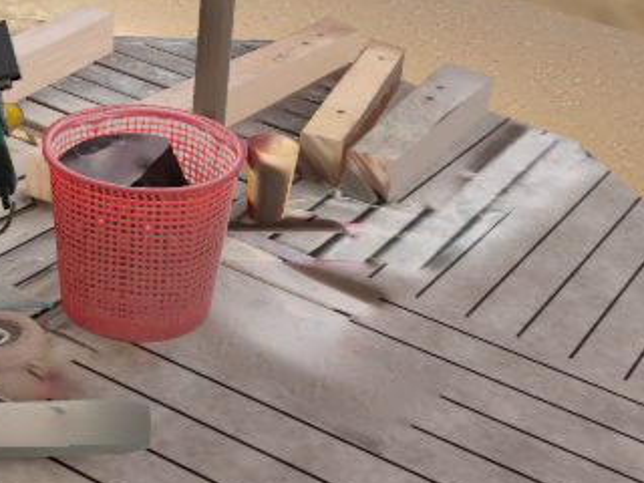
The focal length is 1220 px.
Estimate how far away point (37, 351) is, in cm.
151.0
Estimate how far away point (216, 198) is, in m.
1.490
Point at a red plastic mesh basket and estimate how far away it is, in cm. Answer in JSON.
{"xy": [131, 280], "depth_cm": 150.2}
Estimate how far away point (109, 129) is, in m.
1.625
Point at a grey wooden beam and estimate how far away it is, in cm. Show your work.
Pixel: (389, 153)
Opposite edges: (394, 107), (438, 155)
Size in the image = √((438 − 394)² + (155 − 107)²) = 65 px
Actual size ≈ 11.4 cm
Depth = focal length × actual size ÷ size in the image = 1220 × 11.4 ÷ 65 = 214.0 cm
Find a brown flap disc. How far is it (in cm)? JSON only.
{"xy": [21, 329], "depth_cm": 153.7}
